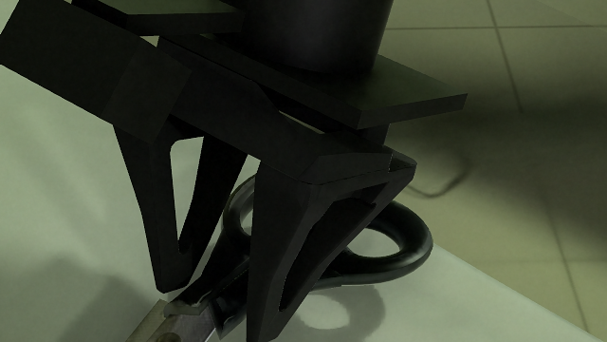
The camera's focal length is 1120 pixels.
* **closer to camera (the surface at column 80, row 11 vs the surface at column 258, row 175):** the surface at column 80, row 11
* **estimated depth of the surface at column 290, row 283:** 384 millimetres
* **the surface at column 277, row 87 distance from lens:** 328 millimetres
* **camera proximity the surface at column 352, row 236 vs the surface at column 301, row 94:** the surface at column 301, row 94
